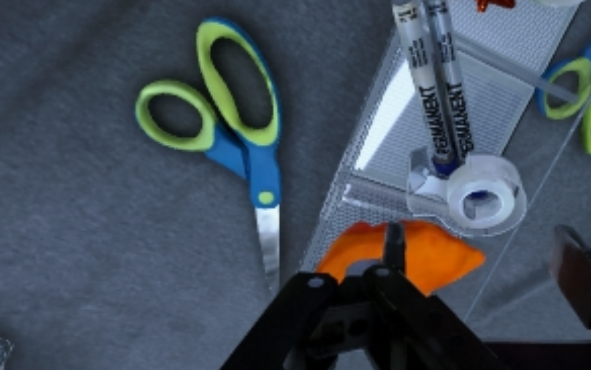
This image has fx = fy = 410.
* **the small clear tape dispenser seen at (x=466, y=213) camera depth (mm):** 252
* **camera-to-pixel (x=223, y=296) distance (mm):** 348
* **pixel (x=577, y=366) distance to camera (mm):** 75
* **3D distance between the small clear tape dispenser seen at (x=466, y=213) and pixel (x=67, y=235) (mm):** 264
* **estimated depth of pixel (x=288, y=180) (mm):** 307
* **pixel (x=213, y=316) distance to camera (mm):** 356
* **pixel (x=221, y=187) range from camera (mm):** 308
